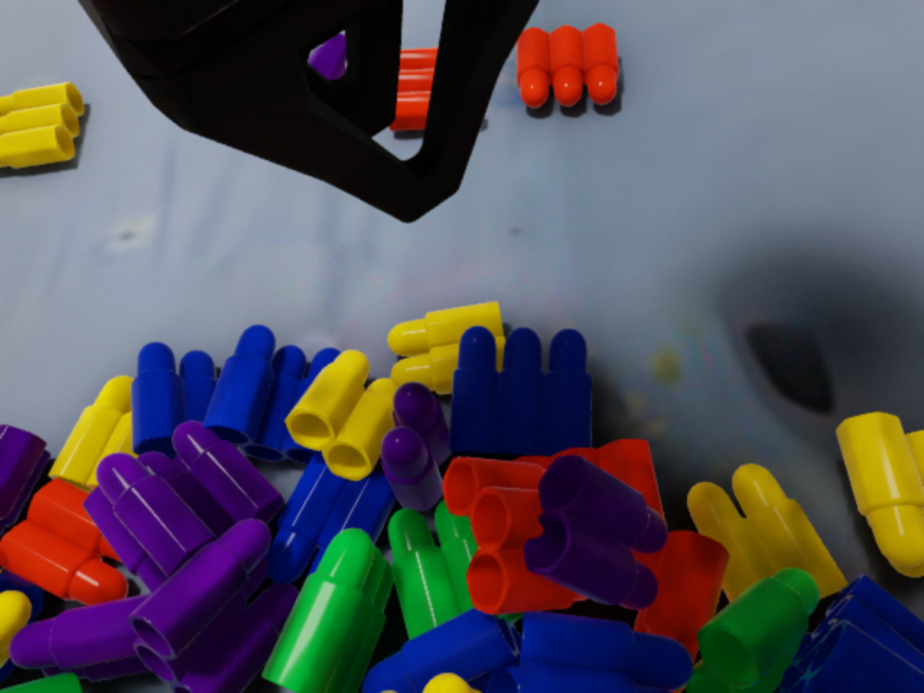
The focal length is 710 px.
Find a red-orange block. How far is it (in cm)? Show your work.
Pixel: (504, 490)
Edge pixels: (493, 459), (532, 610)
Apparent span = sqrt((532 - 493)^2 + (610 - 459)^2) = 156 px
True span: about 3.7 cm
Depth = focal length * true span / apparent span = 710 * 3.7 / 156 = 16.8 cm
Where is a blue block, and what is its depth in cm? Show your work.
Pixel: (542, 426)
Edge pixels: (451, 388), (591, 392)
Apparent span = sqrt((591 - 451)^2 + (392 - 388)^2) = 140 px
True span: about 4.2 cm
Depth = focal length * true span / apparent span = 710 * 4.2 / 140 = 21.3 cm
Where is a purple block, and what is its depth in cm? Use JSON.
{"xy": [208, 625], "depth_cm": 18.0}
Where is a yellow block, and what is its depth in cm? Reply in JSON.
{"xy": [45, 114], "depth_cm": 30.8}
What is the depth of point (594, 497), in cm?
16.2
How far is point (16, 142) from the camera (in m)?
0.301
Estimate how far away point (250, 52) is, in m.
0.078
